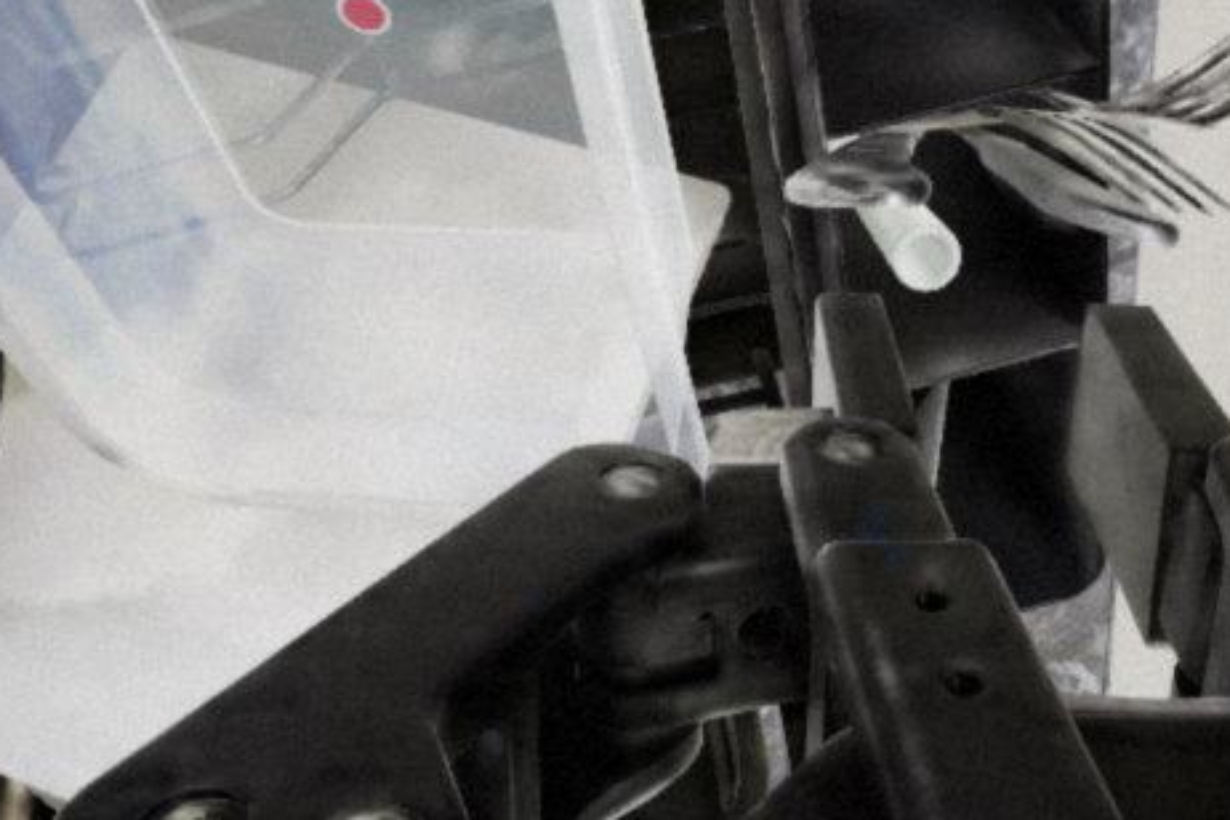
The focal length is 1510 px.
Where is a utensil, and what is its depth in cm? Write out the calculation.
Pixel: (866, 174)
Opposite edges: (802, 167), (918, 167)
Apparent span = 918 - 802 = 116 px
Physical span ≈ 1.7 cm
Distance = focal length · physical span / apparent span = 1510 · 1.7 / 116 = 22.1 cm
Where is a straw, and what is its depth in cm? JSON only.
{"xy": [919, 264], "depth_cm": 22.8}
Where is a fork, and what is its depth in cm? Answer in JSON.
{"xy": [1151, 113], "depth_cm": 27.4}
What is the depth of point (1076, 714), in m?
0.098
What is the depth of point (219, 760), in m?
0.088
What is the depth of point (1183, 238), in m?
1.696
